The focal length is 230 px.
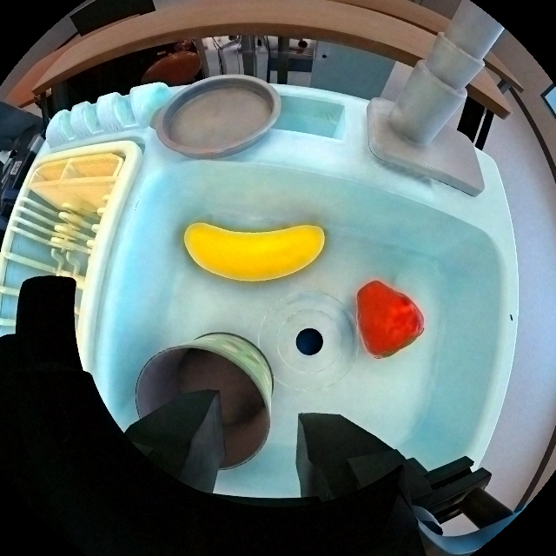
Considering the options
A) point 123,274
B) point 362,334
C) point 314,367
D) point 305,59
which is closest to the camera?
point 123,274

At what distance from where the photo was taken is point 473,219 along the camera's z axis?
99 millimetres

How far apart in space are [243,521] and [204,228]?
135 mm

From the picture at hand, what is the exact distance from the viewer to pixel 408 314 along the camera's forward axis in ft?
0.351

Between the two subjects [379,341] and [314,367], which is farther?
[314,367]

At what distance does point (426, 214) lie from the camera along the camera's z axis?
4.15 inches

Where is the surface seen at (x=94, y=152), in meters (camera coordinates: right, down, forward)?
(-0.110, -0.075, 0.094)

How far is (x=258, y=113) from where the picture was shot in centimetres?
10.1

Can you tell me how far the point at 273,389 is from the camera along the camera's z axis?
13.7 cm

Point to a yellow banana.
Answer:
(248, 254)

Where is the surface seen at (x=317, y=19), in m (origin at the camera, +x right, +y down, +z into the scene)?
(0.036, -0.236, 0.115)

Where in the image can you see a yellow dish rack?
(87, 173)

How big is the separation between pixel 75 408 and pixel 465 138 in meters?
0.195

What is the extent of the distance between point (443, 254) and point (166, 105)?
0.205 meters

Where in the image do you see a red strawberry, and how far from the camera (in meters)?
[387, 320], 0.110 meters

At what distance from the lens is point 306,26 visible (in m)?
0.111

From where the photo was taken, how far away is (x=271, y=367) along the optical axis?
14.3 cm

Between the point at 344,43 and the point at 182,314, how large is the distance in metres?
0.260

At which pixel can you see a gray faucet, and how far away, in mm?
[456, 166], 95 mm

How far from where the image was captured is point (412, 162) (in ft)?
0.314

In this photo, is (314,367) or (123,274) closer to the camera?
(123,274)
